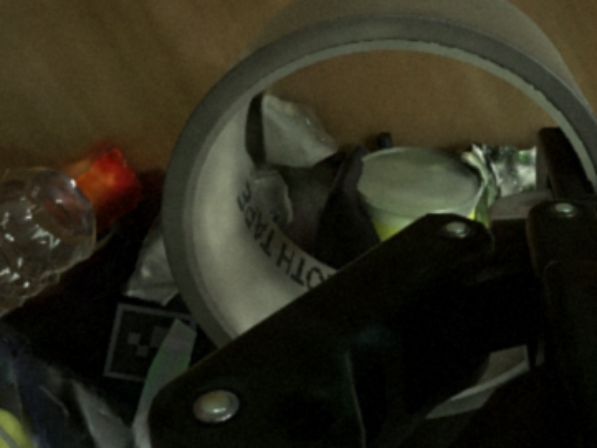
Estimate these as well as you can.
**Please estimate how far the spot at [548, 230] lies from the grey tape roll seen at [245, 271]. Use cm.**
7.8

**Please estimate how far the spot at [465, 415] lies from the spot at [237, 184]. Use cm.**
24.6

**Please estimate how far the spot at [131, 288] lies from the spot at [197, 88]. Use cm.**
11.3

